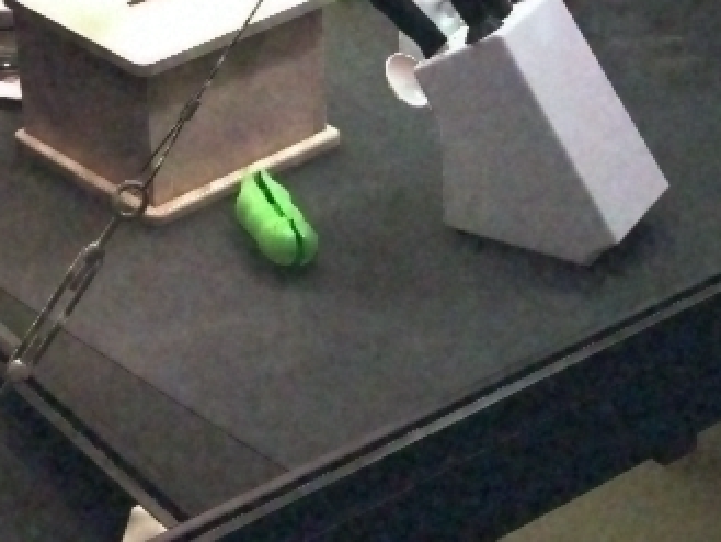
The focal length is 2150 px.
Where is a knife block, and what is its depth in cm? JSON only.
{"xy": [533, 178], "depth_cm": 119.0}
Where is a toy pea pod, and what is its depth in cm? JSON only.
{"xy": [257, 211], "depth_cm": 123.9}
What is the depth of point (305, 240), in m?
1.205
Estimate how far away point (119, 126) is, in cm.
127.2
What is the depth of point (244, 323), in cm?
117.6
